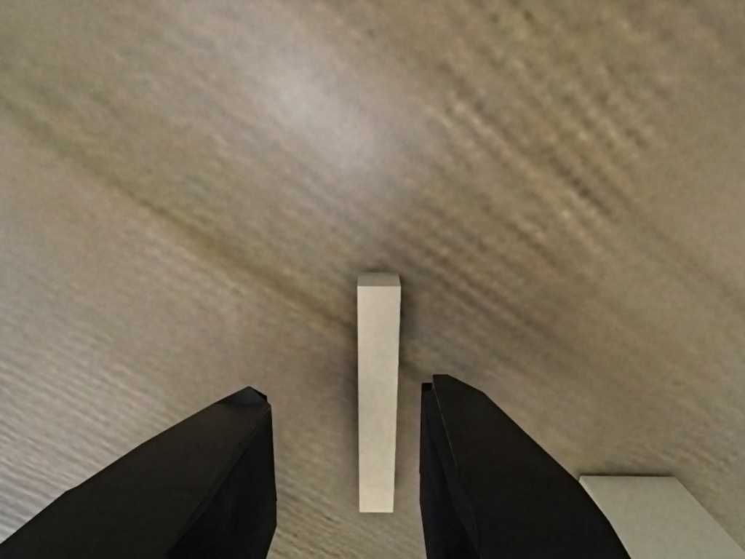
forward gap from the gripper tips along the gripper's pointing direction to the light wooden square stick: 1.4 centimeters
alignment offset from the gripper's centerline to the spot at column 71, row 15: 5.6 centimeters left / 8.5 centimeters up
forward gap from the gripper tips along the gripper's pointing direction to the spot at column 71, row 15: 1.4 centimeters
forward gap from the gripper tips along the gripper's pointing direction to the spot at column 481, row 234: 2.1 centimeters
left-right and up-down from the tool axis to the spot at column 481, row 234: 3.0 centimeters right / 4.2 centimeters up
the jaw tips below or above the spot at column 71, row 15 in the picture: below
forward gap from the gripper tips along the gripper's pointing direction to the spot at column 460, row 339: 2.6 centimeters
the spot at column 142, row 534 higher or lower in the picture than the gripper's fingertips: lower
